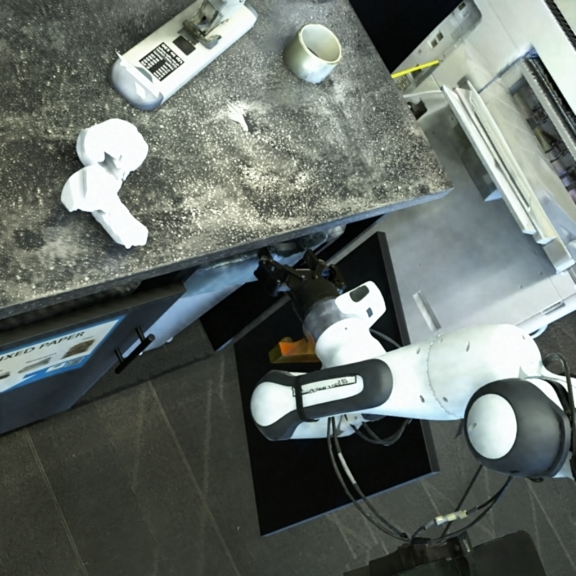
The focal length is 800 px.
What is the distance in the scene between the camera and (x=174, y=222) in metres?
1.051

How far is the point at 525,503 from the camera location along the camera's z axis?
236.9cm

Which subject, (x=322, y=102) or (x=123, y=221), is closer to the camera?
(x=123, y=221)

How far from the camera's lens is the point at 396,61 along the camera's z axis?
246.8cm

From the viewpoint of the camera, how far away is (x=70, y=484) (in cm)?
170.4

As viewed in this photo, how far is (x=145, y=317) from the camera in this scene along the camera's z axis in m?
1.266

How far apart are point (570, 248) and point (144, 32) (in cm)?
92.3

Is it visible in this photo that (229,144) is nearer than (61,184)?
No

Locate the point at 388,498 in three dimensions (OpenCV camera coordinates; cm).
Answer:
(26.4, 55.5, 211.9)

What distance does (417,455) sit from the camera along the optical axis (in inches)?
53.84

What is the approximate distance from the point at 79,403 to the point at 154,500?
10.72 inches

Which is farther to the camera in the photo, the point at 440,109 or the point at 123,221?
the point at 440,109

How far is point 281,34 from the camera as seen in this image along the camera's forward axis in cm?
132.9

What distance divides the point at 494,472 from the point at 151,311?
4.816 ft

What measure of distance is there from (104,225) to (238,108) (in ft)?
1.135

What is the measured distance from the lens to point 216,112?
46.25 inches

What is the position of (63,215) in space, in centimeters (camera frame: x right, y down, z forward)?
(-27.1, -8.7, 96.9)

